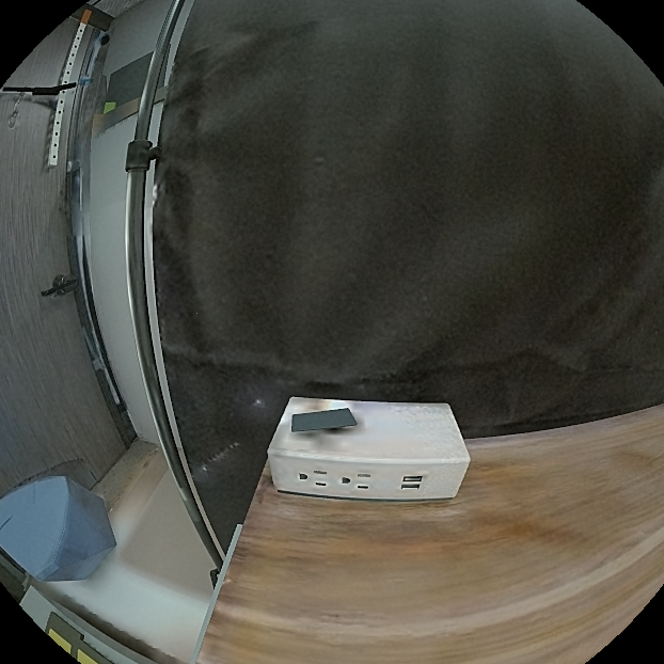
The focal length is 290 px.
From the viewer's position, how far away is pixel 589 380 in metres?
0.237

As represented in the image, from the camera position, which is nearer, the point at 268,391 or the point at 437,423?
the point at 437,423

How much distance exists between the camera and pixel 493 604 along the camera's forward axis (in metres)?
0.093

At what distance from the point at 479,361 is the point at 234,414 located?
272 millimetres

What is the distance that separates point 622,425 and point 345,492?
0.356 metres

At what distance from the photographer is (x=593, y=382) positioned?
23.7cm

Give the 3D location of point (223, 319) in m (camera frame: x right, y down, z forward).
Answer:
(-0.107, -0.012, 0.269)

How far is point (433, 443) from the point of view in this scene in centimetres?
18.0

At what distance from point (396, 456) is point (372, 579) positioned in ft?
0.275

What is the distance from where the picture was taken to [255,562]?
0.135m

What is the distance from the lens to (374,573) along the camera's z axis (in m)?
0.129

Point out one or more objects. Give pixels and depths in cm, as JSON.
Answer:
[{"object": "white power outlet box", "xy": [399, 462], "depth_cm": 16.7}]

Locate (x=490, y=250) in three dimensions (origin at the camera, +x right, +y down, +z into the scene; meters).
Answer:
(0.136, -0.070, 0.212)

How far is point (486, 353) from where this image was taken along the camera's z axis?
246 mm

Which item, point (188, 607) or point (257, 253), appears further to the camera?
point (188, 607)

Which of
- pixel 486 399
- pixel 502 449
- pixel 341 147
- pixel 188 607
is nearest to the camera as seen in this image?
pixel 341 147

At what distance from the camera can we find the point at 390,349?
25.7 cm

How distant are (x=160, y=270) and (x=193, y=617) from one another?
1069mm
